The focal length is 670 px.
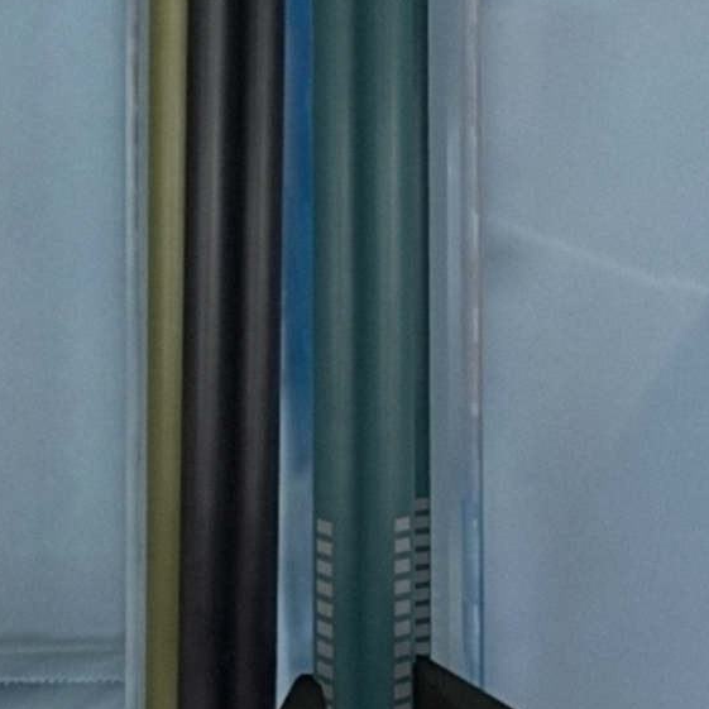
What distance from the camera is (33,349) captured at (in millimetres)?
104

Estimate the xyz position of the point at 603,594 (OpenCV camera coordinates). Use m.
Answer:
(0.036, 0.034, 0.115)

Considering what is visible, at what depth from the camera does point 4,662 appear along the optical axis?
11.1cm

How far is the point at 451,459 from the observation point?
9.6cm

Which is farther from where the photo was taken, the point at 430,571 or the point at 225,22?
the point at 430,571

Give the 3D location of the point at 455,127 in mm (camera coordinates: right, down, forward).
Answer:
(13, -31, 88)

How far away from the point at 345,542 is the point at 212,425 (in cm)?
2.3

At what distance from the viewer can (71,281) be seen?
103 millimetres

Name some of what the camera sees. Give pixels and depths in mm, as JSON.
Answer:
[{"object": "black pencil", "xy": [263, 444], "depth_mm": 96}]

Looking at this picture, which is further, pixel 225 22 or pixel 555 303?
pixel 555 303

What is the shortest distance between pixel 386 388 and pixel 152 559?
0.042 metres

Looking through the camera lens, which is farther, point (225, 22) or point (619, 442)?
point (619, 442)

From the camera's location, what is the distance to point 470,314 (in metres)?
0.099

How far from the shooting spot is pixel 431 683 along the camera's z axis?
0.090 m

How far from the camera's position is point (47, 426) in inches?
4.21

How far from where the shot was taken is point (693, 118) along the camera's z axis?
0.341ft

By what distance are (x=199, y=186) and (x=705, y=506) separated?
0.091 metres
